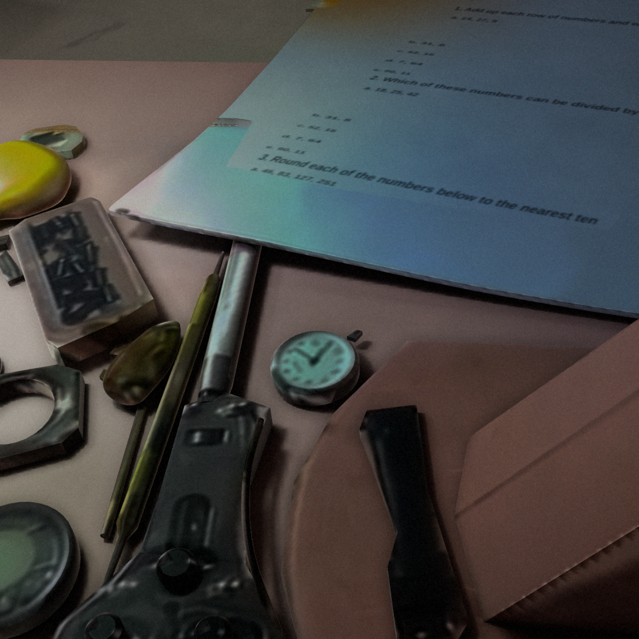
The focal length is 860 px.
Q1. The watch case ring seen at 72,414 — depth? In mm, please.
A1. 232 mm

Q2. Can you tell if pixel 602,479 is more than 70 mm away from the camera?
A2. Yes

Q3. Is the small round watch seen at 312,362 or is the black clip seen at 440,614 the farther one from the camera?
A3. The small round watch

